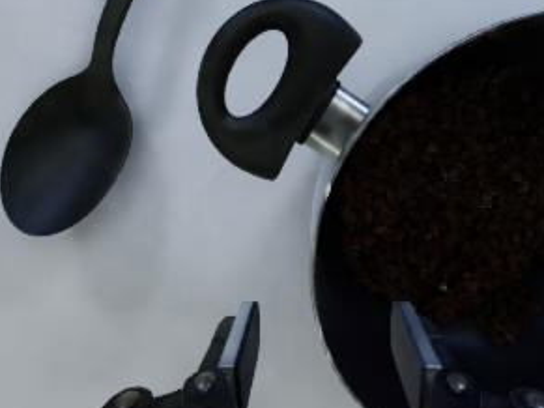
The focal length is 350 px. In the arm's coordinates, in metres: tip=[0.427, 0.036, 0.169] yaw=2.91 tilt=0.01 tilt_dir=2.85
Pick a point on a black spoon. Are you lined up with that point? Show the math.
Black spoon: at (86, 150)
Spot straight below the gripper: (317, 225)
Gap right in the picture ≈ -0.168 m
Gap up in the picture ≈ 0.051 m
Picture right, in the arm's axes = (cos(yaw), sin(yaw)) = (cos(2.91), sin(2.91)) = (-0.973, 0.230)
Picture up, in the arm's axes = (-sin(yaw), cos(yaw)) = (-0.230, -0.973)
Move = gap right × picture right + gap up × picture up = -0.168 × (-0.973, 0.230) + 0.051 × (-0.230, -0.973) = (0.152, -0.088) m
New position = tip + move = (0.427, 0.036) + (0.152, -0.088) = (0.579, -0.052) m
Distance to move = √(0.152² + (-0.088)²) = 0.176 m
Lined up (within 0.02 m)? 0.176 ≥ 0.02, so no
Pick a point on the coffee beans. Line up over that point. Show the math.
Coffee beans: at (419, 292)
Spot straight below the gripper: (317, 225)
Gap right in the picture ≈ 0.081 m
Gap up in the picture ≈ -0.064 m
Picture right, in the arm's axes = (cos(yaw), sin(yaw)) = (cos(2.91), sin(2.91)) = (-0.973, 0.230)
Picture up, in the arm's axes = (-sin(yaw), cos(yaw)) = (-0.230, -0.973)
Move = gap right × picture right + gap up × picture up = 0.081 × (-0.973, 0.230) + (-0.064) × (-0.230, -0.973) = (-0.064, 0.081) m
New position = tip + move = (0.427, 0.036) + (-0.064, 0.081) = (0.363, 0.117) m
Distance to move = √((-0.064)² + 0.081²) = 0.103 m
Already lined up (within 0.02 m)? 0.103 ≥ 0.02, so no
